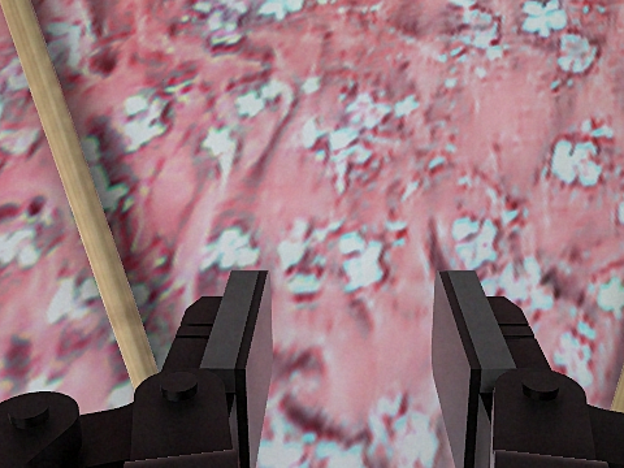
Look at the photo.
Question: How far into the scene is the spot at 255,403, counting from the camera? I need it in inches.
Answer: Approx. 5.2 in.

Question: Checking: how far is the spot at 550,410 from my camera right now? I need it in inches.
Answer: Approx. 4.2 in.

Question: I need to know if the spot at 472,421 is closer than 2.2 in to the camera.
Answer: No.

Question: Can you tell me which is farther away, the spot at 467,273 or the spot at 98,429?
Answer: The spot at 467,273.

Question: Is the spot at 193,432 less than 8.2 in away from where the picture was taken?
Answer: Yes.

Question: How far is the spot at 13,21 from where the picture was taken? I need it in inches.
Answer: Approx. 8.3 in.

